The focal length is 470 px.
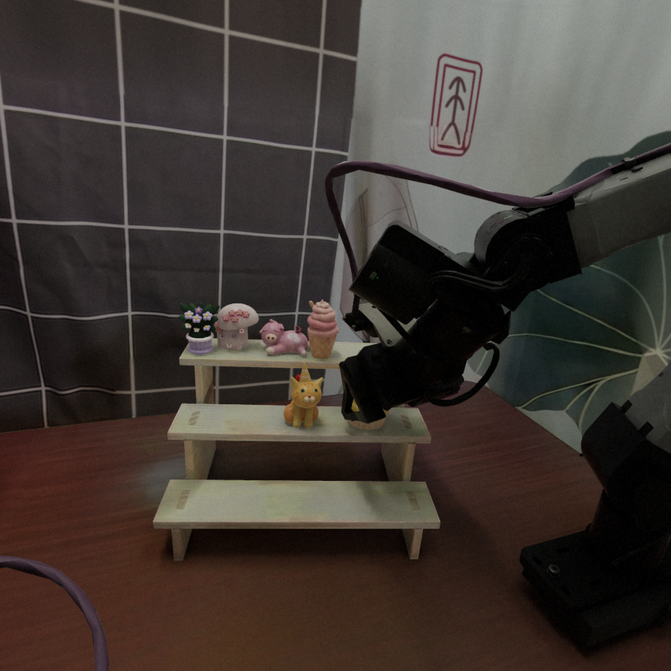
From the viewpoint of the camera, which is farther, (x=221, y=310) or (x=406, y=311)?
(x=221, y=310)

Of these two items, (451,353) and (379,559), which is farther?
(379,559)

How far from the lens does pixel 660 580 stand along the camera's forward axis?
0.44 metres

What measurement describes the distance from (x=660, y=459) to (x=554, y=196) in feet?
0.80

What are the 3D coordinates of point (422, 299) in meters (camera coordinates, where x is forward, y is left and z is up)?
(0.379, -0.070, 0.029)

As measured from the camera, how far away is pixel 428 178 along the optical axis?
286mm

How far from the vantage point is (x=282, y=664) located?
0.39m

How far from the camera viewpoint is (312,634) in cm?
41.5

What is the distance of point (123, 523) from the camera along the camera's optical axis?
1.722 feet

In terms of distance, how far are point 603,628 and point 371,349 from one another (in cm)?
31.3

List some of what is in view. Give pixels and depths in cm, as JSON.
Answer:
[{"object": "tall pink toy", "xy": [322, 313], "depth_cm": 54.6}]

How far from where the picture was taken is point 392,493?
52.4 cm

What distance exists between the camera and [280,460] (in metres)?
0.65

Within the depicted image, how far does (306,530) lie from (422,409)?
1.148ft

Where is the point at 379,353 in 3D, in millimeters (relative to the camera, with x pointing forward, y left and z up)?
(459, -43, -18)

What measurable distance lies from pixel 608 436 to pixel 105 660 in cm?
42.6

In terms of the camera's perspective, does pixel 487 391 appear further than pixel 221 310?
Yes

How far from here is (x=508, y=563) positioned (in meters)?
0.50
